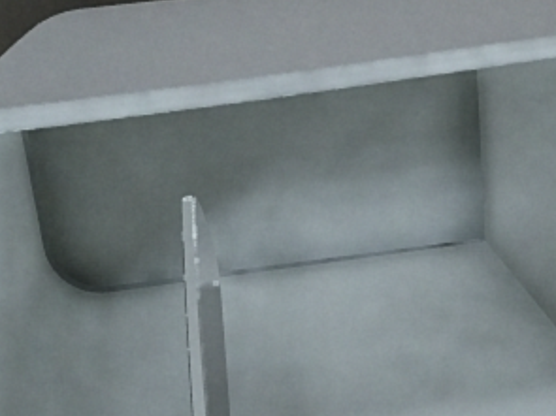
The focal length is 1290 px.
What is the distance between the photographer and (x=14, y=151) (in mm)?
187

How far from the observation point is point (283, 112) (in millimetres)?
201

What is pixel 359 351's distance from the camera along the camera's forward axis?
0.576 feet

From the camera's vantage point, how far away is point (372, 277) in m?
0.20

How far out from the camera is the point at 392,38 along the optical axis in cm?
11.7

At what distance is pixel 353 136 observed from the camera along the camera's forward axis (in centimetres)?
20.4

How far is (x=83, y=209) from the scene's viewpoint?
0.20m

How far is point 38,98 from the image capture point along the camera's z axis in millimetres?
107

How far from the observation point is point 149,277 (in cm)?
20.7

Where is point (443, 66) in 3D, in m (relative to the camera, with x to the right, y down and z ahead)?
(0.014, -0.011, 0.105)

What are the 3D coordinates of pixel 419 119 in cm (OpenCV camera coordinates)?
(2.2, -1.4, 20.4)
